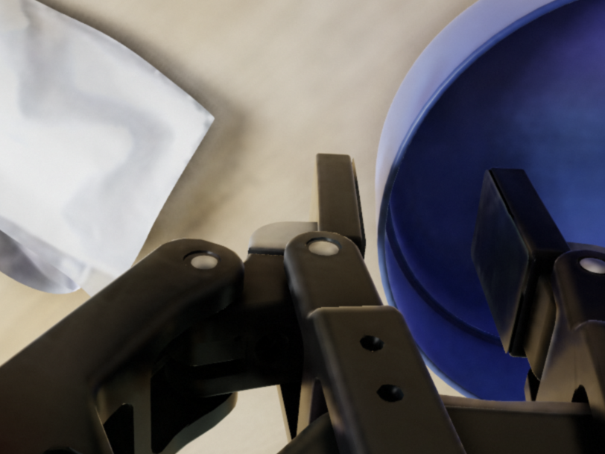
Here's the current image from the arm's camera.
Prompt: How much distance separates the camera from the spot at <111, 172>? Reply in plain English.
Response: Measured from the camera, the spot at <111, 172> is 19.8 cm away.

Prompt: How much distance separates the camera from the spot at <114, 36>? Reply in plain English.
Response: Measured from the camera, the spot at <114, 36> is 20.4 cm away.

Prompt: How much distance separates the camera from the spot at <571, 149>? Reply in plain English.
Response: Measured from the camera, the spot at <571, 149> is 21.3 cm away.

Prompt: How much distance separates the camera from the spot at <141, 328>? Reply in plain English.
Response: Measured from the camera, the spot at <141, 328> is 10.4 cm away.

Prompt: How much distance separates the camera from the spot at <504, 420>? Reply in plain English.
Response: Measured from the camera, the spot at <504, 420> is 9.7 cm away.

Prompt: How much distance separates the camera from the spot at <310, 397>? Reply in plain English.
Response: Measured from the camera, the spot at <310, 397> is 10.6 cm away.

